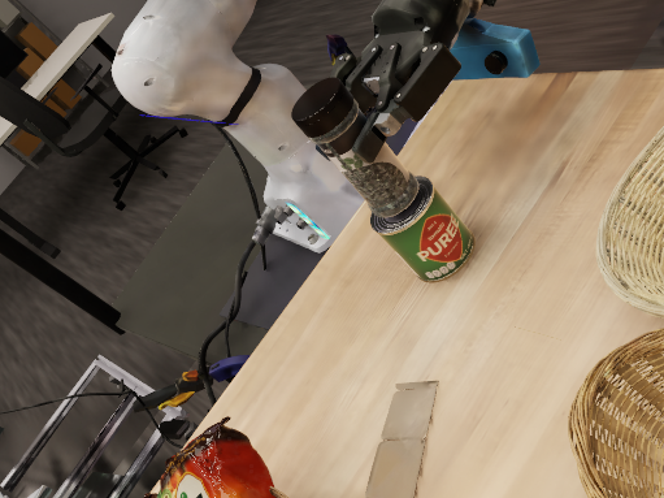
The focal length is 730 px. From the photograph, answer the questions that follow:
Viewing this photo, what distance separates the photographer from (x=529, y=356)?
563 mm

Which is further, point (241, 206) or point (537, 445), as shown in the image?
point (241, 206)

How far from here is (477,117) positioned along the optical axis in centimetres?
81.1

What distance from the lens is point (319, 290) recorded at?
794 mm

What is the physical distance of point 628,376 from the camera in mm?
435

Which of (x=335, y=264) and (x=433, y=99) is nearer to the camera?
(x=433, y=99)

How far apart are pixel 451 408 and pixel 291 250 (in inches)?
21.45

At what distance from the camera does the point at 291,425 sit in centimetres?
68.4

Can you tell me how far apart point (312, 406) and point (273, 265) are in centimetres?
43.3

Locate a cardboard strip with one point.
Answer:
(408, 453)

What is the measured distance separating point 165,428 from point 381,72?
2.667 feet

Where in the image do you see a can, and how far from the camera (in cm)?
(443, 233), 65.0 cm

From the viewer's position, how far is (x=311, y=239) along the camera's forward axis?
1.03m

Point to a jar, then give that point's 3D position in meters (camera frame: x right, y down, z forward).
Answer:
[393, 180], at (0.052, -0.058, 0.624)

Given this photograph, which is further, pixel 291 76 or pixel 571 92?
pixel 291 76

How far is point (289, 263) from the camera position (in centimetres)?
106.9

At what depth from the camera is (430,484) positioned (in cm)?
54.6

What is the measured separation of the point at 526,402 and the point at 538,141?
0.29 meters

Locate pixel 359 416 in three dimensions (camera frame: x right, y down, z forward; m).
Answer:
(0.024, 0.146, 0.637)

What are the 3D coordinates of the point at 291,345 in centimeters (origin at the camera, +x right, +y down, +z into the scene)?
(-4.2, 10.0, 76.3)
